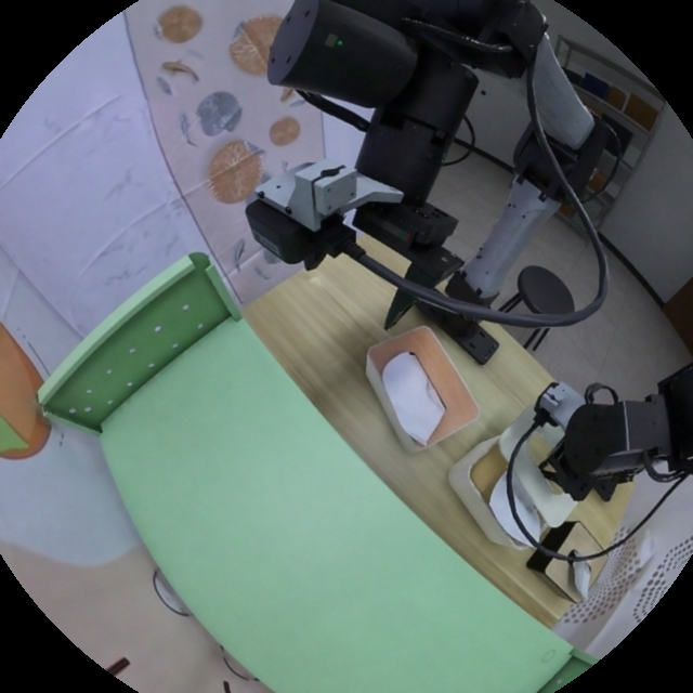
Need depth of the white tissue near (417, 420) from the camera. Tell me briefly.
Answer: About 37.2 centimeters.
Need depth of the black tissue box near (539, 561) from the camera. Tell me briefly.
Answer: About 30.2 centimeters.
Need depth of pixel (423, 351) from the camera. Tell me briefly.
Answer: About 44.2 centimeters.
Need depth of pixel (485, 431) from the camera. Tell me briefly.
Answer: About 46.0 centimeters.
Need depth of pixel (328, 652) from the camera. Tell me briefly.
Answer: About 11.5 centimeters.
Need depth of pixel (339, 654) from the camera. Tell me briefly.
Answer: About 11.4 centimeters.
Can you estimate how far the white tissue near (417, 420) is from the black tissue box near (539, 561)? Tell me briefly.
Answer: approx 37.6 centimeters
